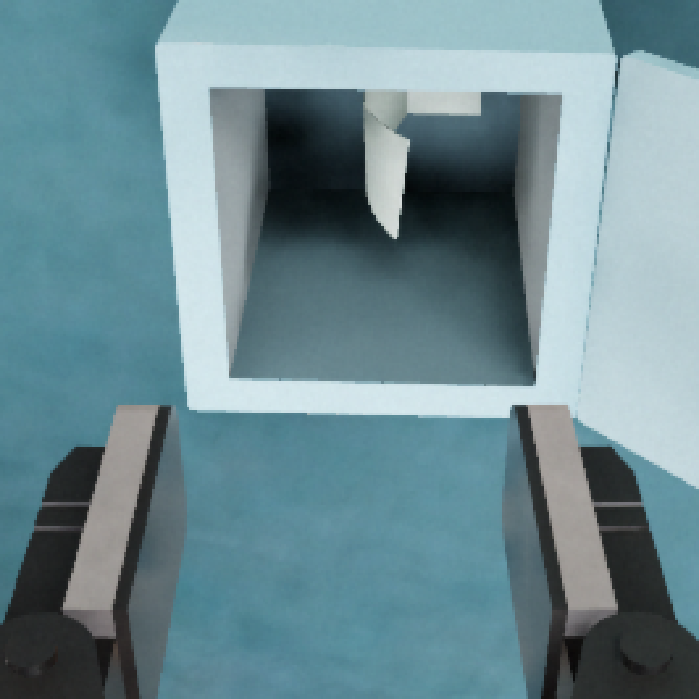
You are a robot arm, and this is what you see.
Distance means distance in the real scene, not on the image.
**How far does the spot at <164, 574> sit from the spot at <314, 11>? Reply in plain English.**
In the real scene, the spot at <314, 11> and the spot at <164, 574> are separated by 10.0cm, point to point.

**What depth does the camera see the spot at <224, 398> at? Reply in plain English.**
Seen from the camera, the spot at <224, 398> lies at a depth of 24.0cm.

**Say the depth of the spot at <164, 574>. Reply in plain English.**
The spot at <164, 574> is at a depth of 15.7cm.

